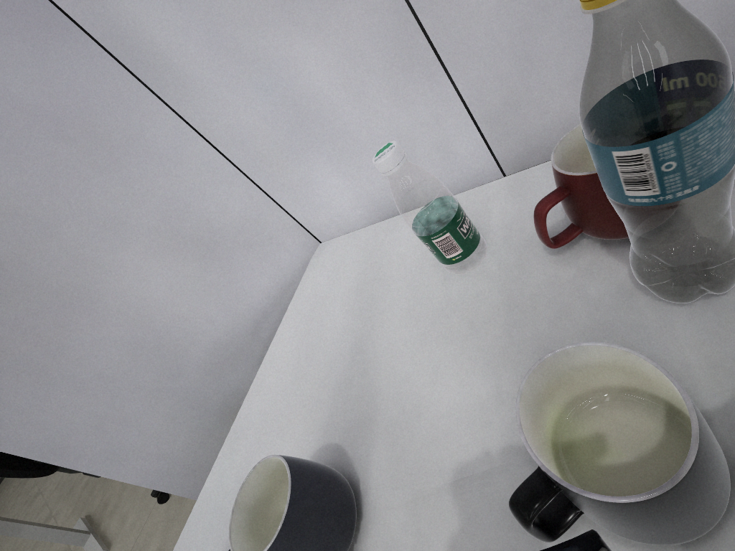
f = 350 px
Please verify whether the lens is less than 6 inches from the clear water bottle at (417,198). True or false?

false

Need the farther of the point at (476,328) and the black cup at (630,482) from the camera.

the point at (476,328)

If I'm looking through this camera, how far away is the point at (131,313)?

20.6 inches

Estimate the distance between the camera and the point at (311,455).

16.3 inches

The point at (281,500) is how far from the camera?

14.2 inches

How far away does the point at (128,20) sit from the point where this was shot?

18.3 inches

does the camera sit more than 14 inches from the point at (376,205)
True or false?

true

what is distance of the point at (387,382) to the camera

15.9 inches

